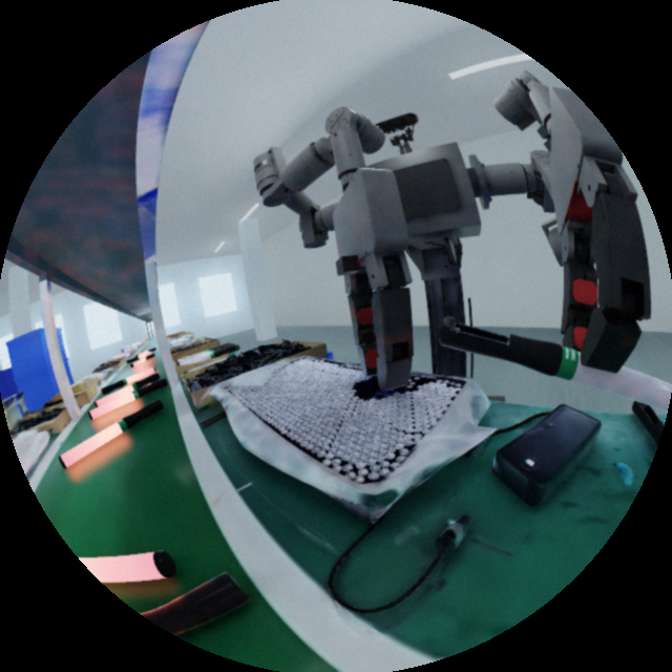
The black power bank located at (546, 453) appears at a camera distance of 6 inches.
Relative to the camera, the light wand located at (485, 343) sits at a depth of 7 inches.
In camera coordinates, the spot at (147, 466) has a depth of 10 inches.
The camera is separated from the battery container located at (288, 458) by 9 inches.
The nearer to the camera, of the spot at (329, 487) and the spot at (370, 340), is the spot at (329, 487).
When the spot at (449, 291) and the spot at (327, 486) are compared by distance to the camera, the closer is the spot at (327, 486).
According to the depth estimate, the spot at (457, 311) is 31 inches from the camera.
